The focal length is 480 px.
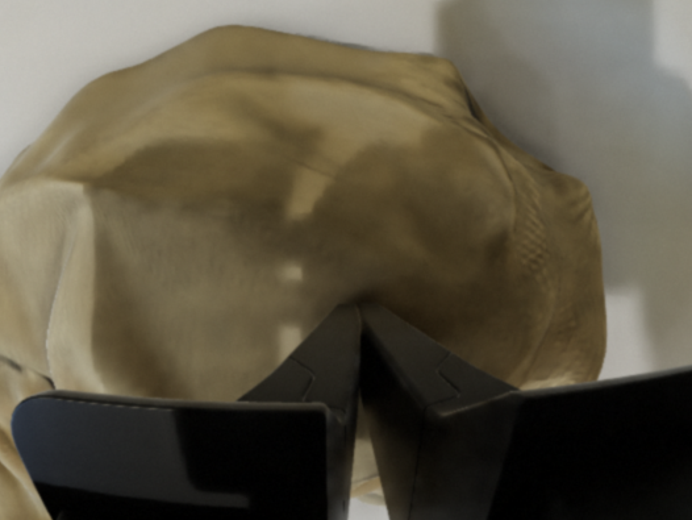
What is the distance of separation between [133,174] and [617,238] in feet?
0.676

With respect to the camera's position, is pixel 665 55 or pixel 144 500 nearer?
pixel 144 500

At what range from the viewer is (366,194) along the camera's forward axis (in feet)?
0.363

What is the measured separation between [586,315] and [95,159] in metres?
0.144

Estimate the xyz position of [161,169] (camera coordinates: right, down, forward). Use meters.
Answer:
(-0.044, -0.021, 0.108)

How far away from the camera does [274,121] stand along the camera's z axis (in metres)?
0.125

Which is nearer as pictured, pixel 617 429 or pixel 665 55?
pixel 617 429

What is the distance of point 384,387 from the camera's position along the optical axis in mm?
78

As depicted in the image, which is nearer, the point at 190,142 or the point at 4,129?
the point at 190,142

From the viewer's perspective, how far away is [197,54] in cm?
16.5

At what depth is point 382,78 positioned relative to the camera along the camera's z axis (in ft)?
0.476

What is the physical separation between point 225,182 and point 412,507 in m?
0.076

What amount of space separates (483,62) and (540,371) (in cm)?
14.4

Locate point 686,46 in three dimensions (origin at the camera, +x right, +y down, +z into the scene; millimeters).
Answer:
(210, -126, 223)

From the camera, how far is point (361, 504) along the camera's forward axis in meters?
0.183

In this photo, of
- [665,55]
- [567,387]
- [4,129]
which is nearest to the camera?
[567,387]

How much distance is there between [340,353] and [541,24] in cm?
21.3

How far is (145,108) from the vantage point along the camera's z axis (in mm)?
124

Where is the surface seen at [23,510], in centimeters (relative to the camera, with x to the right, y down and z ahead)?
(-11.9, 9.6, 13.5)

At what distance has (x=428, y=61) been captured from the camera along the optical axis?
0.158 meters

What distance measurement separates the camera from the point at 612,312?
0.202 metres

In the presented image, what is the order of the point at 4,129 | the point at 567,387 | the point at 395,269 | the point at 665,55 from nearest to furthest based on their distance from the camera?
the point at 567,387
the point at 395,269
the point at 4,129
the point at 665,55

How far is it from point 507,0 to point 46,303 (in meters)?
0.237
